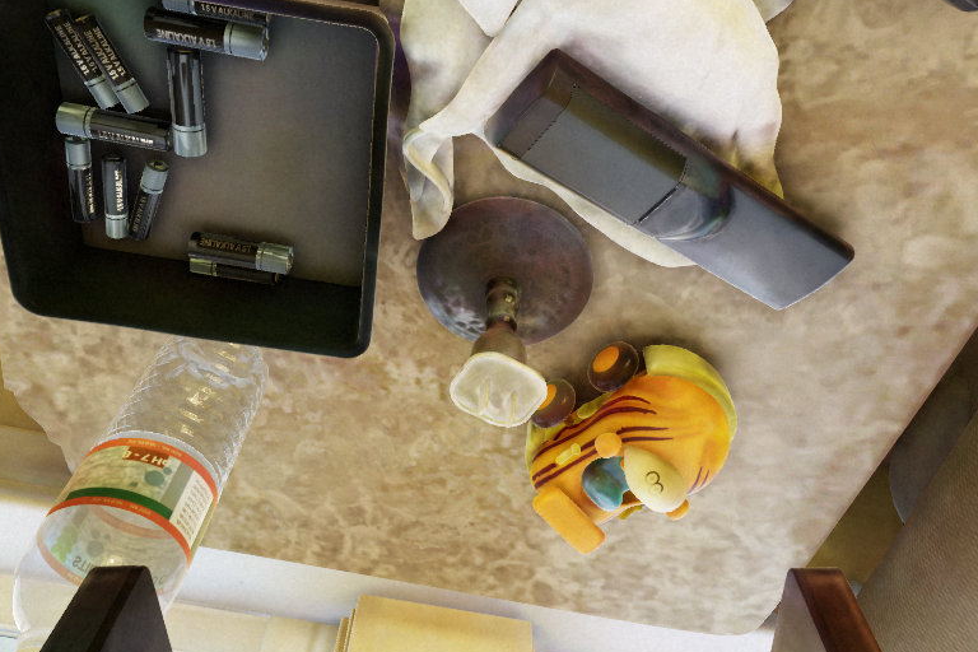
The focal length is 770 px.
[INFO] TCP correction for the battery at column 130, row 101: left: 16.6 centimetres, up: 0.2 centimetres
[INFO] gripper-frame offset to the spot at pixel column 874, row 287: right: 20.0 centimetres, down: 10.2 centimetres, forward: 27.4 centimetres
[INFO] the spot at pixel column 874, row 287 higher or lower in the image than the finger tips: higher
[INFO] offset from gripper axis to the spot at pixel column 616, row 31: right: 4.6 centimetres, up: 4.1 centimetres
